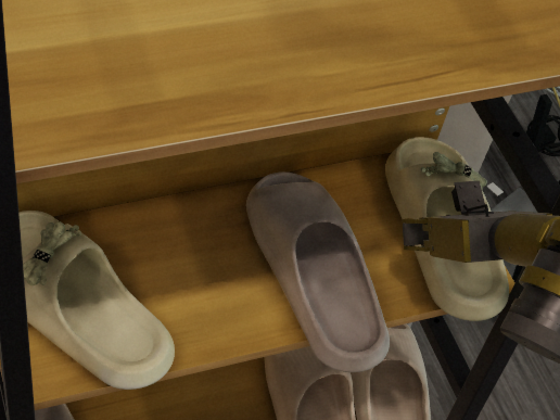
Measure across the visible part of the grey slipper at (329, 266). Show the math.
Physical size ≈ 9.6 cm
Endpoints: (283, 290), (361, 250)
Apparent size = sqrt((361 - 283)^2 + (290 - 250)^2) = 88 px
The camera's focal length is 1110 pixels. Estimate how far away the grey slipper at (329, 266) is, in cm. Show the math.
Distance = focal length * physical size / apparent size = 1110 * 9.6 / 88 = 121.1 cm
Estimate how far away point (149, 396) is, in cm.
155.7
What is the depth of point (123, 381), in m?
1.130
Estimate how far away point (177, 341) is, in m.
1.187
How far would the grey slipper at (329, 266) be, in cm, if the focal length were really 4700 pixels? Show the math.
Distance = focal length * physical size / apparent size = 4700 * 9.6 / 88 = 512.7 cm
